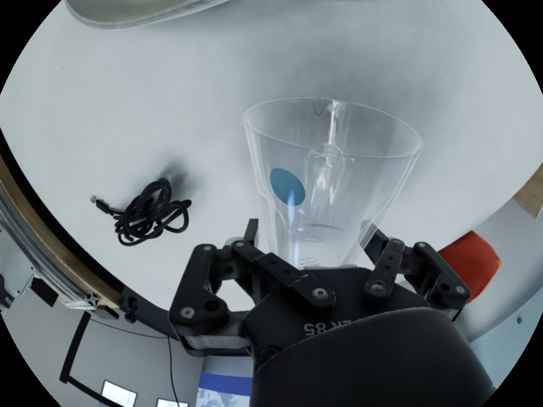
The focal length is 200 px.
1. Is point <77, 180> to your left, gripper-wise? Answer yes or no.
Yes.
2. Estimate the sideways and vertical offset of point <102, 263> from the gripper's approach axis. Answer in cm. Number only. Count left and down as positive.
(+37.5, +13.6)
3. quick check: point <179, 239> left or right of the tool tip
left
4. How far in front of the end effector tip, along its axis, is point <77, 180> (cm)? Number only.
1.5
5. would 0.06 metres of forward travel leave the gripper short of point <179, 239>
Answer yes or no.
No.
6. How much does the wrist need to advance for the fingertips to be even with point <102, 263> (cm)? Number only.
7.3
